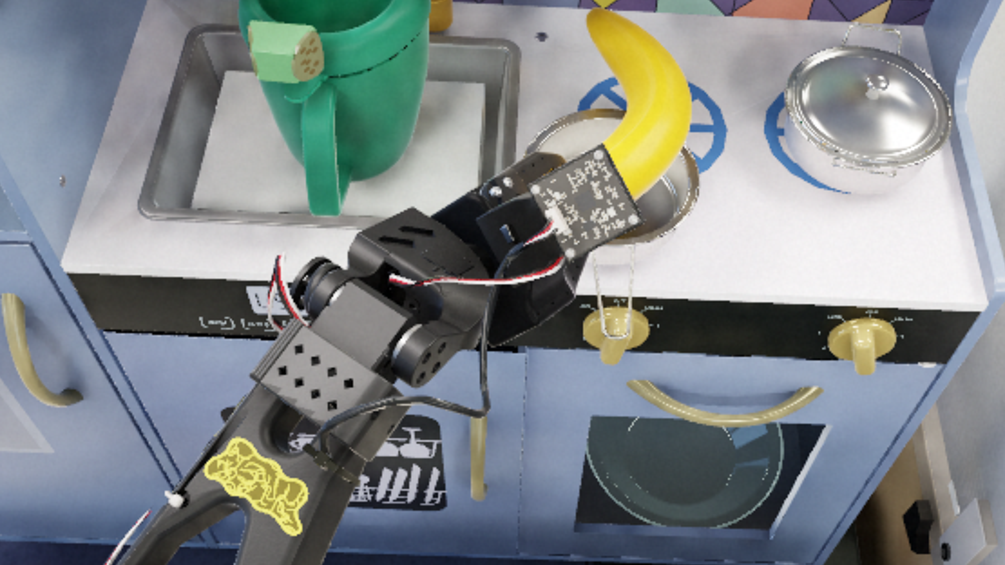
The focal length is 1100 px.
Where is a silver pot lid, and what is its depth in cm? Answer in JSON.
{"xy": [861, 104], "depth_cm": 64.4}
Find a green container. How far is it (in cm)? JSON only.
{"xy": [341, 140], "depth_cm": 61.1}
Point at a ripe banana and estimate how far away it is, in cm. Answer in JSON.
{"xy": [647, 84], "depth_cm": 58.2}
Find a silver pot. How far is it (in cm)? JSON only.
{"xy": [833, 162], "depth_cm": 63.0}
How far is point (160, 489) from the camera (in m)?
0.854
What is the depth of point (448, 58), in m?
0.719
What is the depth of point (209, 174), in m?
0.655
